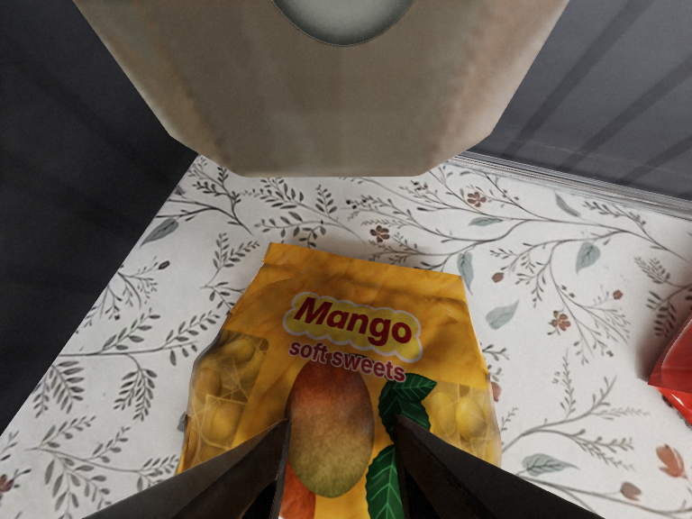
the spot at column 87, row 347 range from camera ... 146 millimeters
the spot at column 368, row 233 compared to the spot at column 213, row 368, nearer ... The spot at column 213, row 368
closer to camera (the spot at column 207, row 130 vs the spot at column 278, row 509) ... The spot at column 207, row 130
Distance (the spot at column 213, row 368, the spot at column 368, row 233) ... 133 millimeters
direct distance the spot at column 462, row 248–the spot at column 87, row 347 ... 281 millimeters
the spot at column 207, row 130–the spot at column 526, row 403 distance ... 201 millimeters
